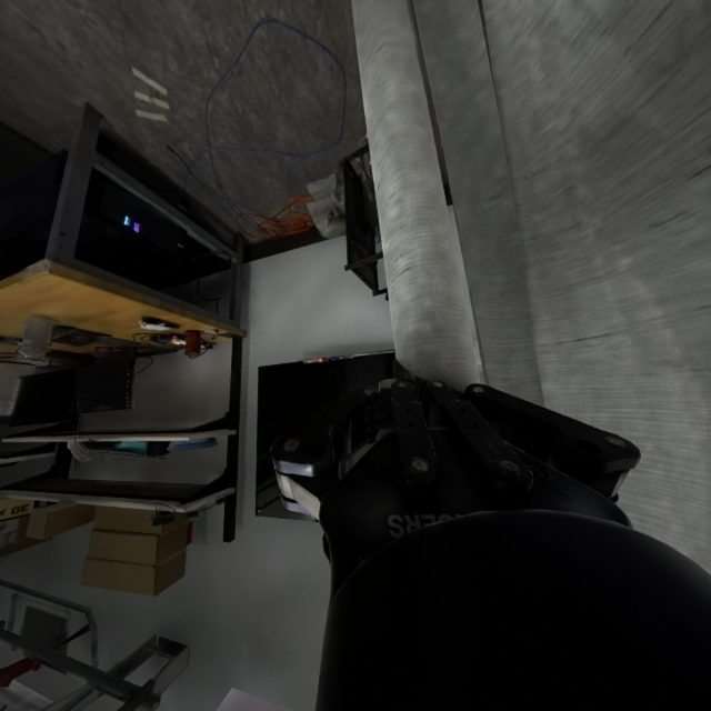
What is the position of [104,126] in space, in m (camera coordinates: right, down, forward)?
(-1.126, -1.031, 1.083)

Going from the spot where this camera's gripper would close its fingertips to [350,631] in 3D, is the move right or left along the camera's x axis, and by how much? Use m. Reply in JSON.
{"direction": "left", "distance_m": 0.036}

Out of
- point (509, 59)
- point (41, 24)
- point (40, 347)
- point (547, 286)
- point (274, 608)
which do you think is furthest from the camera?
point (274, 608)

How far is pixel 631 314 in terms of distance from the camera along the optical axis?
0.555 ft

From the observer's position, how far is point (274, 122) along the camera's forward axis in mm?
1101

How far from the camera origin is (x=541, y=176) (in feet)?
0.723

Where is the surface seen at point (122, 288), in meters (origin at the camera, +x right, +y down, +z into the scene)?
(-0.994, -0.287, 1.029)

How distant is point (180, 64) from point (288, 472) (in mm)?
1537

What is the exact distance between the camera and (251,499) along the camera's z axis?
4.854ft

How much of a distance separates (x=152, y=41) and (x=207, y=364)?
154.8cm

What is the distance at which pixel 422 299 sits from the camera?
0.147m

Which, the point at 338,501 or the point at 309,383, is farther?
the point at 309,383

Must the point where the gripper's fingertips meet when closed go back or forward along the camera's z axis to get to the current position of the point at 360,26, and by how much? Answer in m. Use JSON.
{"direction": "forward", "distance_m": 0.080}

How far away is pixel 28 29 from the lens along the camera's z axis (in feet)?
2.649

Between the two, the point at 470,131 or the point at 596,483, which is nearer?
the point at 596,483

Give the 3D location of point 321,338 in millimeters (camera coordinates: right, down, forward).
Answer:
(-214, -109, 1525)

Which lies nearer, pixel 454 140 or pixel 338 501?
pixel 338 501

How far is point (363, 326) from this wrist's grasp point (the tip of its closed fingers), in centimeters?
128.9

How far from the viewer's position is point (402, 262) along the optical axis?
0.161 m

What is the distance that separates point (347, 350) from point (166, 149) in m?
1.351

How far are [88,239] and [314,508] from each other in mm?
1755

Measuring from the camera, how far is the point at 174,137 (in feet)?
3.736

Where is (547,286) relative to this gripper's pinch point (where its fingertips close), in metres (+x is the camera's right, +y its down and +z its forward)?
(0.133, -0.073, 0.039)

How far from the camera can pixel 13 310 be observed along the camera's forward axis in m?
1.086

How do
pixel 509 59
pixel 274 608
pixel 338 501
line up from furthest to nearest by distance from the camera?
pixel 274 608
pixel 509 59
pixel 338 501

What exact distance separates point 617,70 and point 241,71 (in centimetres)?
133.2

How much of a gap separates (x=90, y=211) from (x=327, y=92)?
1.118 m
